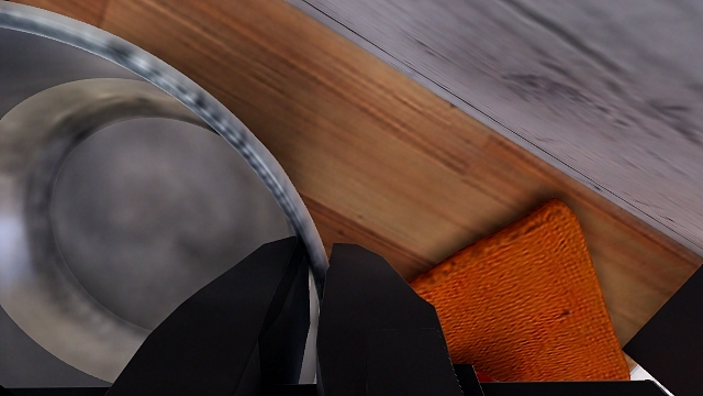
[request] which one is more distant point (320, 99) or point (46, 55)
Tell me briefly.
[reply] My answer is point (320, 99).
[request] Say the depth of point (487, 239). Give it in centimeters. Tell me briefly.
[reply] It's about 10.7 cm away.
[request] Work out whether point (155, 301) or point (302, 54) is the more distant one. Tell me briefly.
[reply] Point (155, 301) lies farther out.
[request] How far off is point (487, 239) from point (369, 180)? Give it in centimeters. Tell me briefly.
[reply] Straight line: 4.6 cm.
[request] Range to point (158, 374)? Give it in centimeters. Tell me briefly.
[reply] Maybe 3.5 cm.
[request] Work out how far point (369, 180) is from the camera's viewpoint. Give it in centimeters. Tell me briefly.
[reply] It's about 10.6 cm away.
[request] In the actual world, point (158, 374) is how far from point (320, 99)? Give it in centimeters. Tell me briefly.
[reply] Best guess: 8.2 cm.
